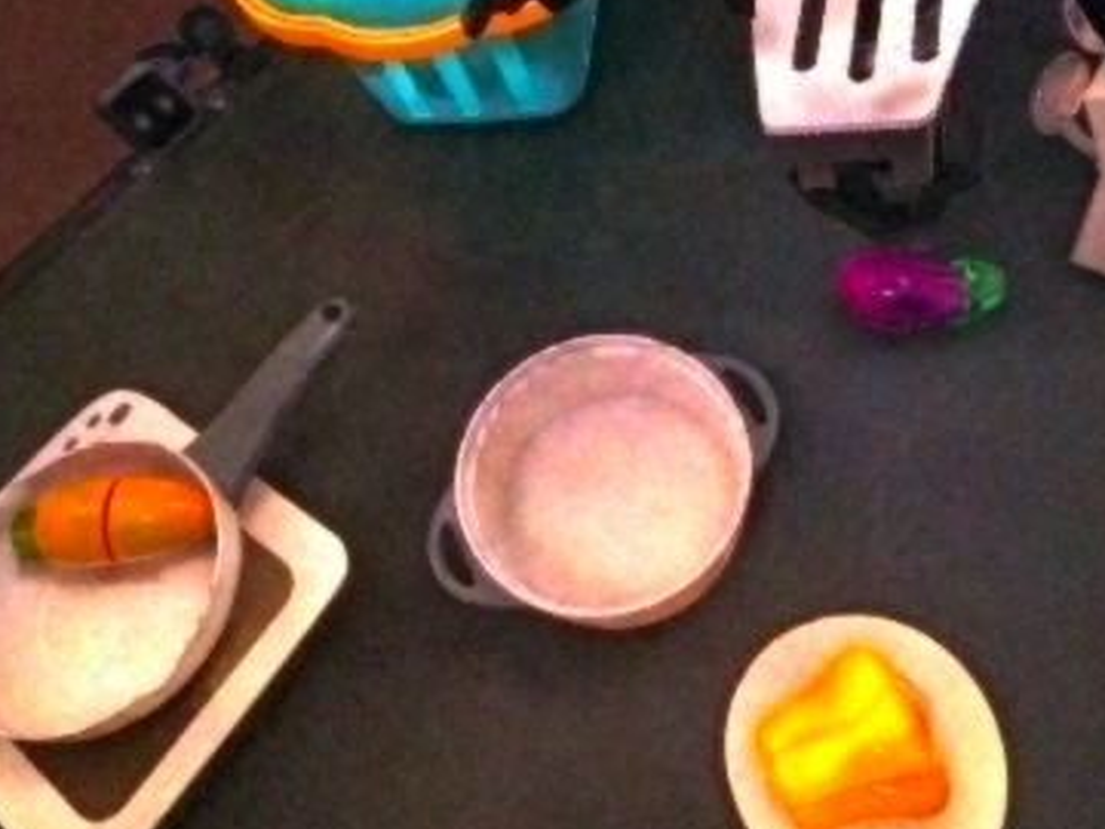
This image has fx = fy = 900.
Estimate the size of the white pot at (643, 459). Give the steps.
Physical size ~ 11.9 cm
Edges: (553, 616), (656, 341)
Apparent size = sqrt((656 - 553)**2 + (616 - 341)**2) = 294 px
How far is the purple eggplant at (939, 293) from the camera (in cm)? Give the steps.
Physical size ~ 7.1 cm
Edges: (838, 293), (1003, 293)
Apparent size = 1003 - 838 = 165 px
Depth = focal length * physical size / apparent size = 900 * 7.1 / 165 = 38.7 cm
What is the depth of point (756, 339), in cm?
42.9
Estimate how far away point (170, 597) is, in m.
0.373
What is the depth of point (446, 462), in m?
0.423
